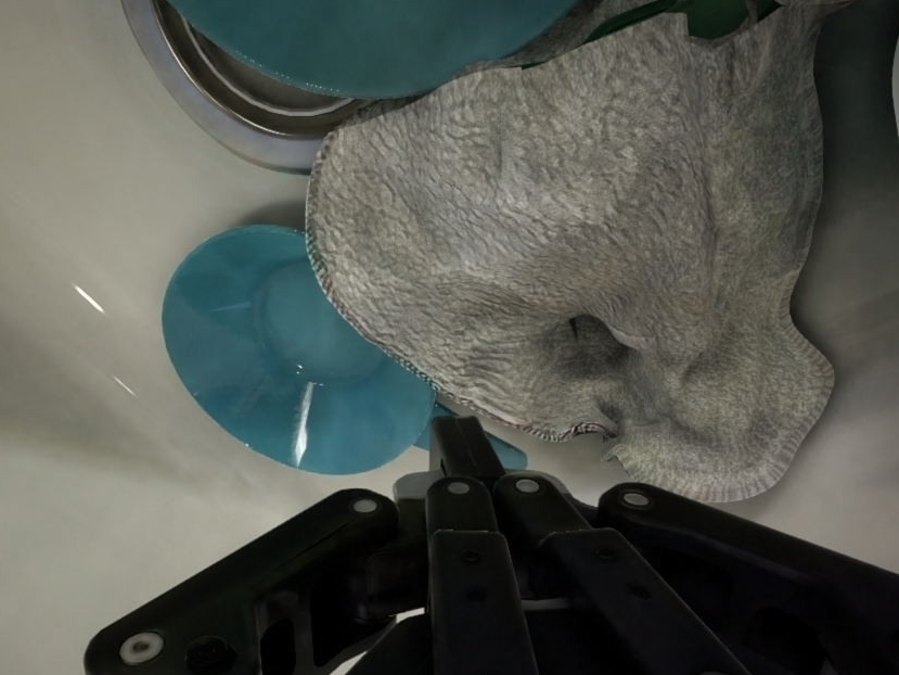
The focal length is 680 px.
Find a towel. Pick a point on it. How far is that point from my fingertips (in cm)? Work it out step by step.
Where the fingertips would meet: at (452, 450), depth ≈ 17.4 cm
Towel: at (693, 215), depth ≈ 15.3 cm
Ahead = object depth - fingertip depth = 15.3 - 17.4 = -2.1 cm
Right of the fingertips ≈ 5.2 cm
Down from the fingertips ≈ -5.4 cm
Straight-line distance = √(ahead² + right² + down²) = √((-2.1)² + 5.2² + (-5.4)²) = 7.8 cm
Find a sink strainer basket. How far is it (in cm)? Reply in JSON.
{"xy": [343, 101], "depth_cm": 21.2}
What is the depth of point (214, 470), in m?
0.310
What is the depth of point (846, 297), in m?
0.196
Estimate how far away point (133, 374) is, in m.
0.295
